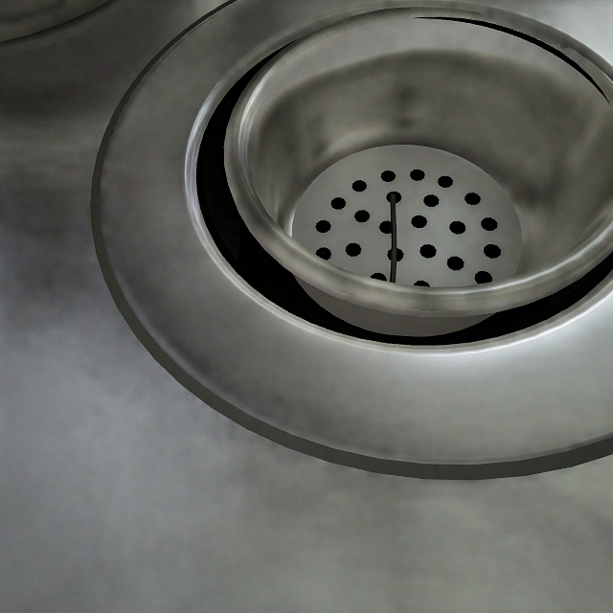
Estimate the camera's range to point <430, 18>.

9.1 cm.

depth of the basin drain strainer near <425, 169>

11.3 cm.

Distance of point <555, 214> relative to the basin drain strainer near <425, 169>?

3.6 cm.

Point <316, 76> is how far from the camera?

9.6 cm.

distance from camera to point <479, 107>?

10.2 cm.

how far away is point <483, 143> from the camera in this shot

10.8 cm.

